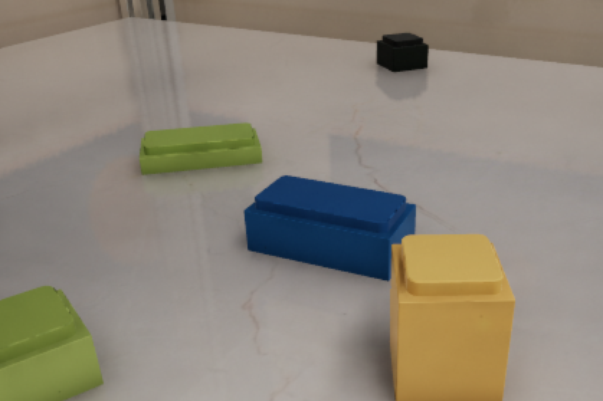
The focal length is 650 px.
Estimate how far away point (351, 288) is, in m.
0.251
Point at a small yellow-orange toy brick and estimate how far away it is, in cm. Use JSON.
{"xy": [462, 358], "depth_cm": 18.5}
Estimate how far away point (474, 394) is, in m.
0.192
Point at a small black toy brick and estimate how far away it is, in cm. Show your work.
Location: (402, 52)
Opposite edges: (377, 52), (428, 52)
Apparent span = 428 - 377 = 51 px
Actual span ≈ 4.3 cm
Depth = focal length × actual span / apparent span = 650 × 4.3 / 51 = 54.8 cm
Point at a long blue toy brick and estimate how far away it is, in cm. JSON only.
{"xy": [370, 232], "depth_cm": 25.0}
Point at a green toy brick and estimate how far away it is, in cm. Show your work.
Location: (154, 145)
Opposite edges: (139, 153), (258, 141)
Apparent span = √((258 - 139)² + (153 - 141)²) = 120 px
Actual span ≈ 6.3 cm
Depth = focal length × actual span / apparent span = 650 × 6.3 / 120 = 34.1 cm
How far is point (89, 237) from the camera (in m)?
0.287
